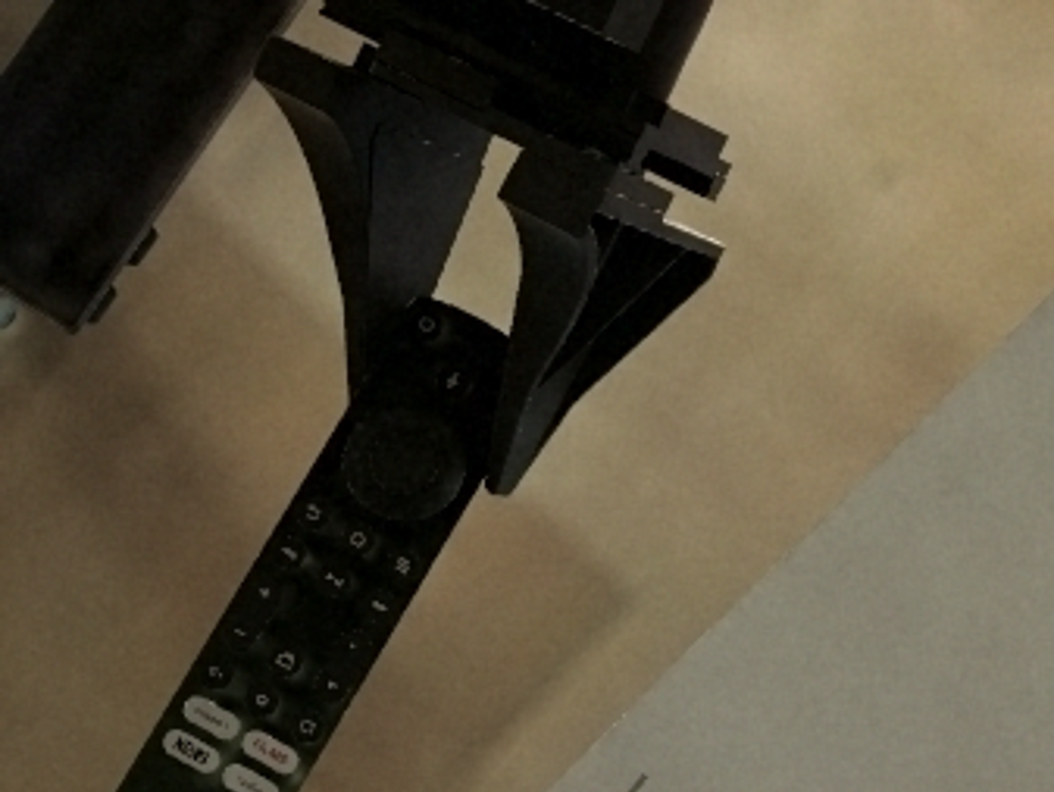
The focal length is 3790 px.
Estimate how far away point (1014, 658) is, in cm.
82.0
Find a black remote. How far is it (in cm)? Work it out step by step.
Location: (370, 477)
Edges: (250, 567), (384, 647)
Size in the image = √((384 − 250)² + (647 − 567)²) = 156 px
Actual size ≈ 3.7 cm
Depth = focal length × actual size ÷ size in the image = 3790 × 3.7 ÷ 156 = 89.9 cm
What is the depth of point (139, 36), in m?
1.37
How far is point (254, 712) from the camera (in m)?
0.89
